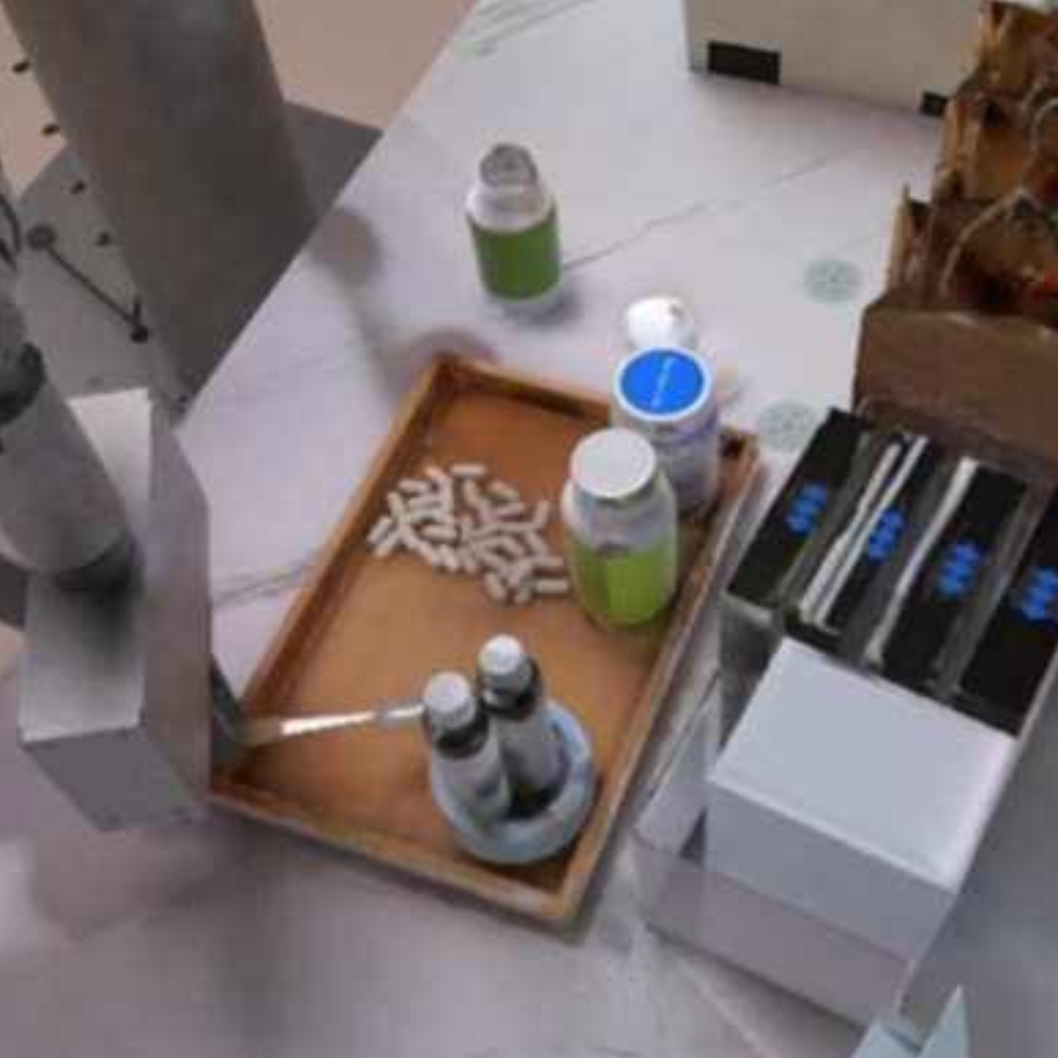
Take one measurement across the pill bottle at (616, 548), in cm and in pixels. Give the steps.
Real span ≈ 5.1 cm
Endpoints: (569, 553), (674, 544)
Span in pixels = √((674 − 569)² + (553 − 544)²) = 105 px
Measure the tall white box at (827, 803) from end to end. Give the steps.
Real span ≈ 9.2 cm
Endpoints: (723, 751), (964, 872)
Span in pixels = √((964 − 723)² + (872 − 751)²) = 270 px
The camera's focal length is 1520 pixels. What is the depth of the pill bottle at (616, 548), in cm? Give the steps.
Depth = focal length × real span / span in pixels = 1520 × 5.1 / 105 = 73.8 cm
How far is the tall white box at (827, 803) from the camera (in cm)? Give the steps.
Depth = focal length × real span / span in pixels = 1520 × 9.2 / 270 = 51.8 cm
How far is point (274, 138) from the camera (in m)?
1.082
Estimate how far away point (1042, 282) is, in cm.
71.8
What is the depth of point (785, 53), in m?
0.953
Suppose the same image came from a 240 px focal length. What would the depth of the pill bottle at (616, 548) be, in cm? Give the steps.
Depth = focal length × real span / span in pixels = 240 × 5.1 / 105 = 11.7 cm
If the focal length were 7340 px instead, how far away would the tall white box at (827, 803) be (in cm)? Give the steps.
Depth = focal length × real span / span in pixels = 7340 × 9.2 / 270 = 250.1 cm
